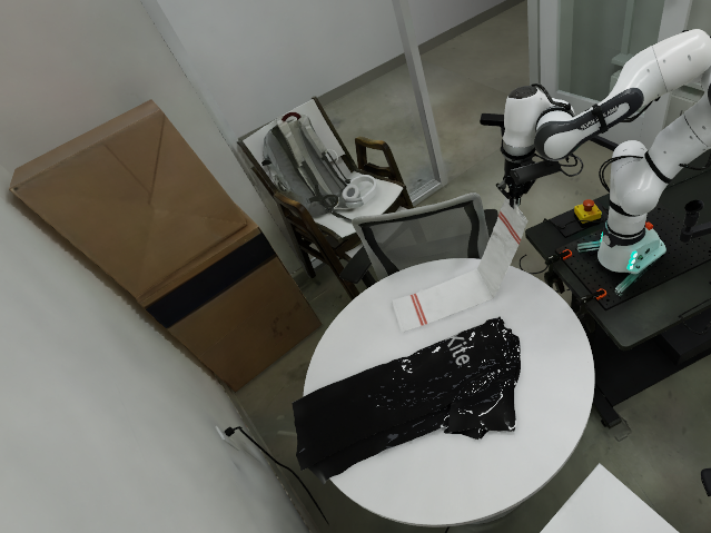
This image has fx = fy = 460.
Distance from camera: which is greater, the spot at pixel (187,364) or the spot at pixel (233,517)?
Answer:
the spot at pixel (187,364)
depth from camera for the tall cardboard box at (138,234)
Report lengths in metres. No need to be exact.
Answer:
1.9 m
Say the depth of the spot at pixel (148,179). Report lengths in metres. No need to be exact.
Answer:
1.9 m
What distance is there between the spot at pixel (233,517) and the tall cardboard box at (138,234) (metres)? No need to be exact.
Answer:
1.1 m
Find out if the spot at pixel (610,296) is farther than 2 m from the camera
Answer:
nope
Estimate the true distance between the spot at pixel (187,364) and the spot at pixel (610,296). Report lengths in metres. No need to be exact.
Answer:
1.8 m
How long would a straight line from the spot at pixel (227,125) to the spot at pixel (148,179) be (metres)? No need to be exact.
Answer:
0.5 m
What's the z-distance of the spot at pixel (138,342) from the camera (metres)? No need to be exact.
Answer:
1.8 m
